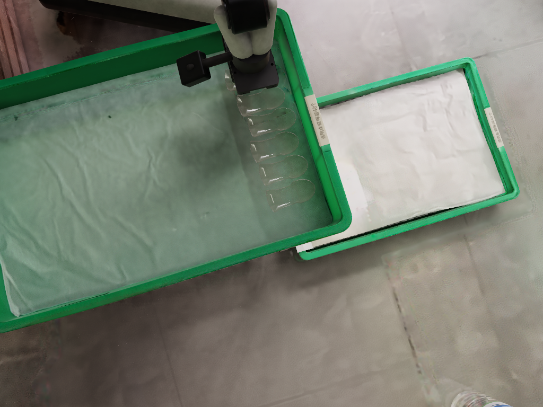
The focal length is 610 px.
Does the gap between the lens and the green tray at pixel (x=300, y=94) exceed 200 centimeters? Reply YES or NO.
NO
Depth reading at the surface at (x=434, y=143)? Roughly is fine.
The distance from the camera to the surface at (x=434, y=143) is 149 centimeters.
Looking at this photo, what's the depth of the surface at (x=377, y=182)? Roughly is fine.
Measured from the camera, the surface at (x=377, y=182) is 146 centimeters away.
